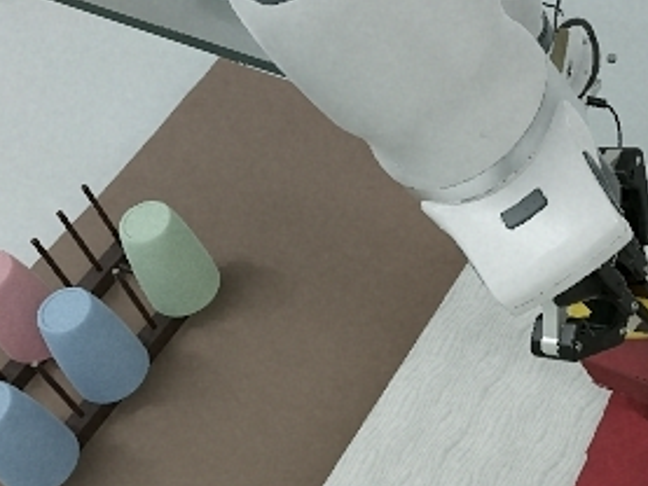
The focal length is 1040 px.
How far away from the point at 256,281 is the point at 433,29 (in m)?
0.759

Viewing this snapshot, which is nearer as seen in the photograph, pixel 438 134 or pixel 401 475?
pixel 438 134

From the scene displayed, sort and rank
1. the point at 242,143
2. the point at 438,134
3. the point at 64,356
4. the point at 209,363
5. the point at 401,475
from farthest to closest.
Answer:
1. the point at 242,143
2. the point at 209,363
3. the point at 64,356
4. the point at 401,475
5. the point at 438,134

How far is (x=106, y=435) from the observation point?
3.447 ft

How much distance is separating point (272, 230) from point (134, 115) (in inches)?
11.37

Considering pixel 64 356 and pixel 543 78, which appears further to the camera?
pixel 64 356

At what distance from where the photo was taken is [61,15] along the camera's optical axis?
1.509 metres

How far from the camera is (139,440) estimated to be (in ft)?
3.404

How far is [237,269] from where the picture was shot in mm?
1143

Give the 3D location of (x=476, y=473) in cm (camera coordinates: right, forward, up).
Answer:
(12.1, 80.9, -18.3)

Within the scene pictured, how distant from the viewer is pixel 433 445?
2.737 ft

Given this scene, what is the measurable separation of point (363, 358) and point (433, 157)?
0.617 m

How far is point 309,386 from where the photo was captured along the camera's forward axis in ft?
3.369

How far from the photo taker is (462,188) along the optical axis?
17.46 inches

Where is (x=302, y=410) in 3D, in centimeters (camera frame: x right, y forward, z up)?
(-2.0, 101.2, -16.3)

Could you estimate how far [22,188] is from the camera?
51.50 inches

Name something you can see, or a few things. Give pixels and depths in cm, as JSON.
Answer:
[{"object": "blue cup", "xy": [61, 318], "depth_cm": 98.3}, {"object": "green cup", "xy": [167, 248], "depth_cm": 102.7}, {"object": "dark brown cup rack", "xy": [113, 260], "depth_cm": 116.4}]

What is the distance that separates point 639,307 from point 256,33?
0.300 meters
